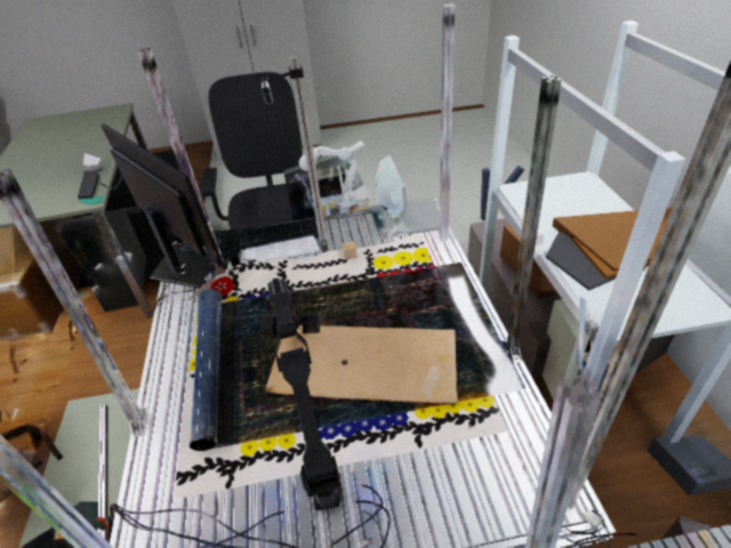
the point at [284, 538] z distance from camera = 4 feet
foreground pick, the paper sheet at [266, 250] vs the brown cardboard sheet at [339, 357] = the brown cardboard sheet
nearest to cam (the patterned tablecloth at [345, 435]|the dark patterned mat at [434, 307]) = the patterned tablecloth
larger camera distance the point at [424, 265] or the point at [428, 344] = the point at [424, 265]
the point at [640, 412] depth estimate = 7 feet
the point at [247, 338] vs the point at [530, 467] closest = the point at [530, 467]
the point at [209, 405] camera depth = 5 feet
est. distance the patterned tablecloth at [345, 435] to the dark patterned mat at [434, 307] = 2 feet
